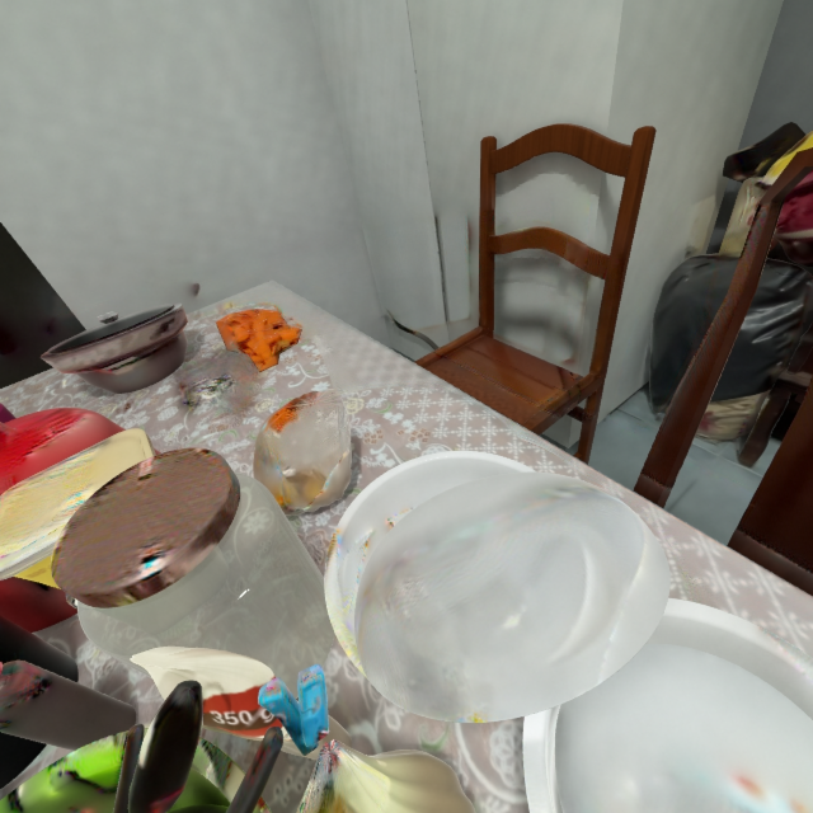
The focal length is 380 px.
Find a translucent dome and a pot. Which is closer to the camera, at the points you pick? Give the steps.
Translucent dome: at (457, 597), depth ≈ 20.5 cm
Pot: at (153, 357), depth ≈ 75.2 cm
Comparison: 20.5 < 75.2
Closer: translucent dome
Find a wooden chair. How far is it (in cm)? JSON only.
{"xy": [506, 370], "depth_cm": 112.4}
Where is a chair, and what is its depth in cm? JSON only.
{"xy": [706, 376], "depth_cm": 43.8}
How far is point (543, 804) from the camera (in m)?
0.189
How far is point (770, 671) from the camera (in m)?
0.224
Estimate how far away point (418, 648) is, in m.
0.203
